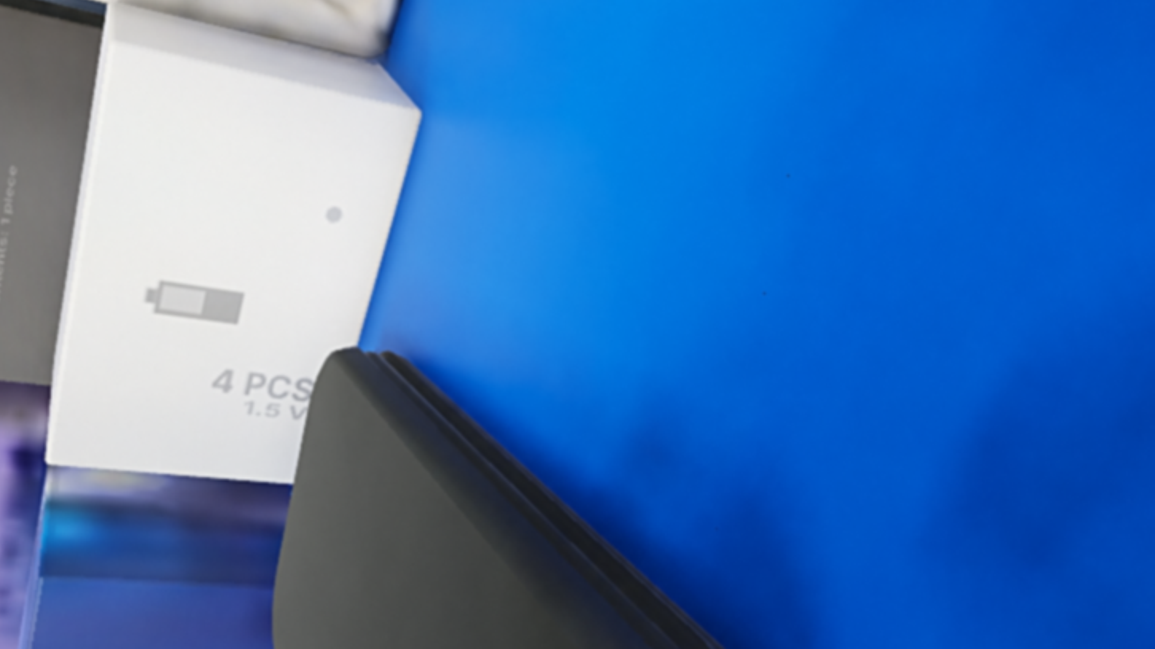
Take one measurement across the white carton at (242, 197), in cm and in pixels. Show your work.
Physical span ≈ 14.4 cm
Endpoints: (201, 477), (267, 36)
Span in pixels = √((267 − 201)² + (477 − 36)²) = 446 px
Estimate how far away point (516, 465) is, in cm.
21.4
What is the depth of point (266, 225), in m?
0.315
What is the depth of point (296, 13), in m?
0.338
